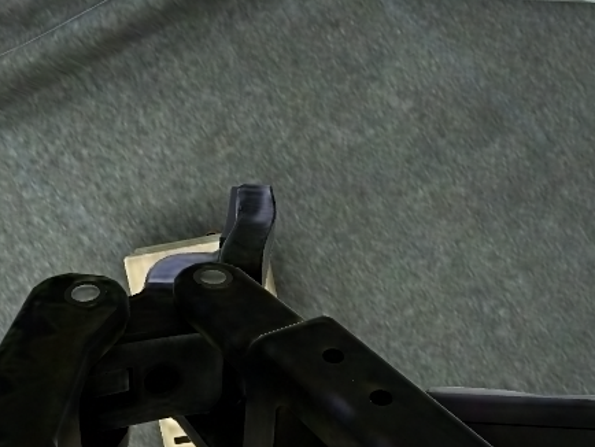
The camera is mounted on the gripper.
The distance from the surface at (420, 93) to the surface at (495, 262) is 7 cm.
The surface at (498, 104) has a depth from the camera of 30 cm.
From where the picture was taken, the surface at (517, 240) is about 31 cm away.
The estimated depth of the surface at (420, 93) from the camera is 30 cm.
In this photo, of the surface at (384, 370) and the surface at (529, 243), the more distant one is the surface at (529, 243).
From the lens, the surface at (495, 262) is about 31 cm away.
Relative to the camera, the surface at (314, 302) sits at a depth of 32 cm.
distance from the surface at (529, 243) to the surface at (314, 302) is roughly 9 cm
